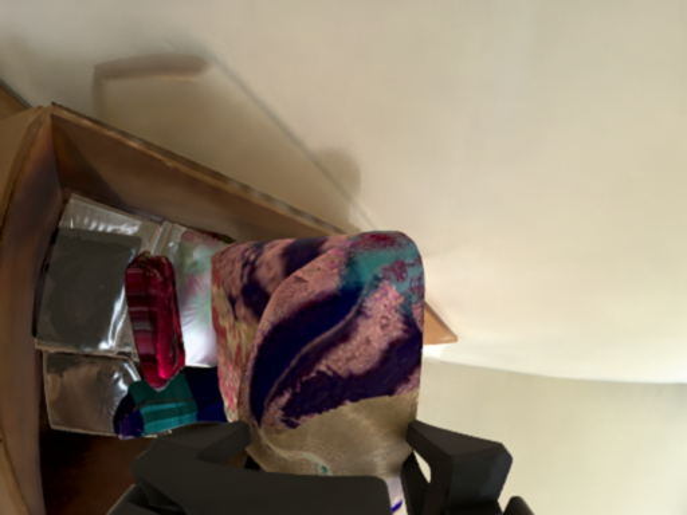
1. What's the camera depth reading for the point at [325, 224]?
282 millimetres
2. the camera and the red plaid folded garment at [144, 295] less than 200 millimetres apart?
no
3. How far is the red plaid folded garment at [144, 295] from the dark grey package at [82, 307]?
105 millimetres
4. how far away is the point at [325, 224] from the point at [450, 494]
246 millimetres
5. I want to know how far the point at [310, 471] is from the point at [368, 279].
83 millimetres
